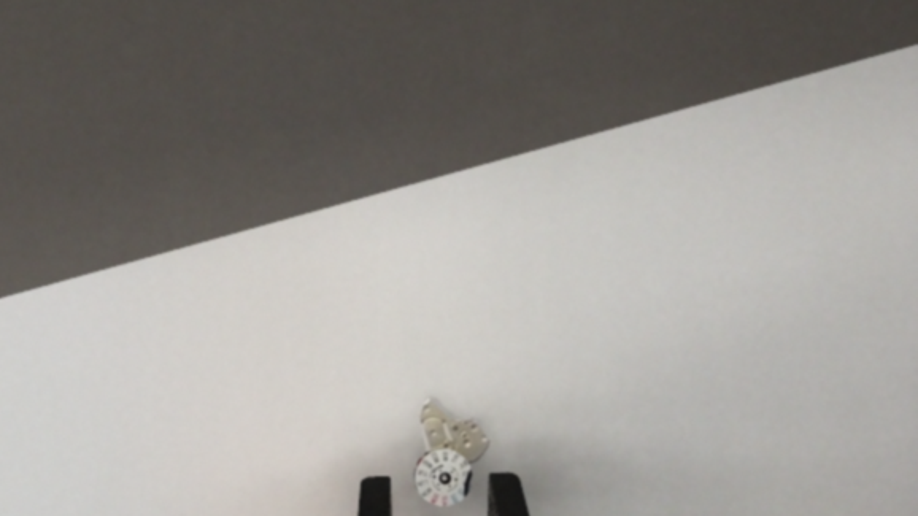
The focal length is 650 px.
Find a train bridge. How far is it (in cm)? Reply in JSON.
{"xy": [469, 438], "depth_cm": 19.3}
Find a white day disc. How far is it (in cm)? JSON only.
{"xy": [435, 467], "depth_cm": 19.1}
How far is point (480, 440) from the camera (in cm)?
19.3
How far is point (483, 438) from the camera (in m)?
0.19
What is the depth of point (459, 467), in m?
0.19
